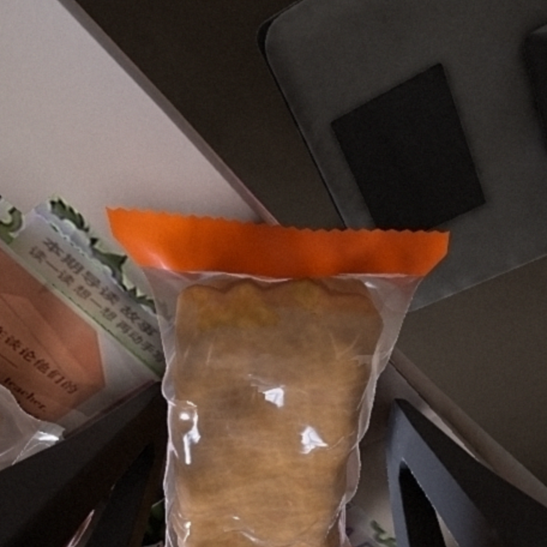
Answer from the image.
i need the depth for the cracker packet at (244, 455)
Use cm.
About 9.1 cm.
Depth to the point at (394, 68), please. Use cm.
About 58.5 cm.
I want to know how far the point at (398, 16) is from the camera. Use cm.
About 56.2 cm.
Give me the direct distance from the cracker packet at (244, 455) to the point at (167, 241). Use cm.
About 4.5 cm.
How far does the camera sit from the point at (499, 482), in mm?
About 72 mm.
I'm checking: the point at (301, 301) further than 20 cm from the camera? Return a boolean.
False
